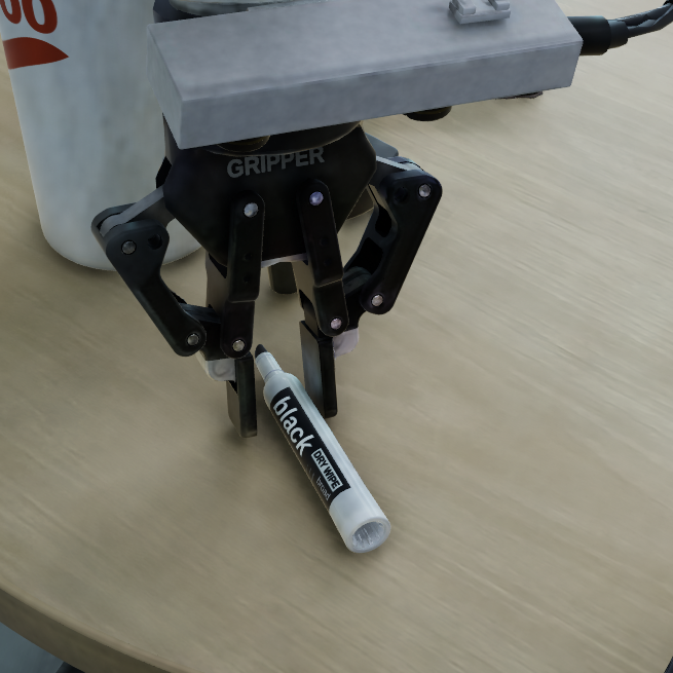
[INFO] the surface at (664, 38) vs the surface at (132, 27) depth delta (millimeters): 224
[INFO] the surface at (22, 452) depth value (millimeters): 605
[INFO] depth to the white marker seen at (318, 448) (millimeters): 576
